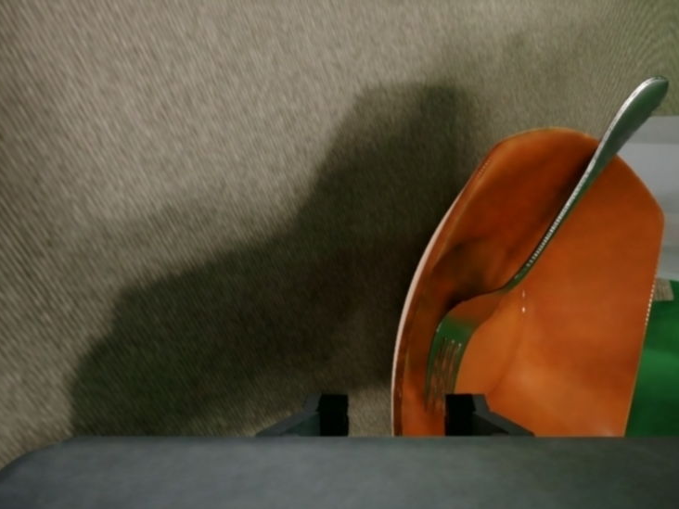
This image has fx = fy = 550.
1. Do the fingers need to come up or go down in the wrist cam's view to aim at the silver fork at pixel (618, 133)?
up
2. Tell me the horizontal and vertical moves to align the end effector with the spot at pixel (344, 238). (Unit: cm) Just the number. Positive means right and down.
-2.3, -6.0
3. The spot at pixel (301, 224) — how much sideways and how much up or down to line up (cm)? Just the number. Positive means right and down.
-3.8, -6.8
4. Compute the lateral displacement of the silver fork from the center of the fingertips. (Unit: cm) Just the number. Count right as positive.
10.3
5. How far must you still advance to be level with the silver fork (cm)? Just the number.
7.1
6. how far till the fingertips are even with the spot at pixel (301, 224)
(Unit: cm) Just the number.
2.4
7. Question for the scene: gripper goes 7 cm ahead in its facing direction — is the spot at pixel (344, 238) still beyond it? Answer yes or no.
no
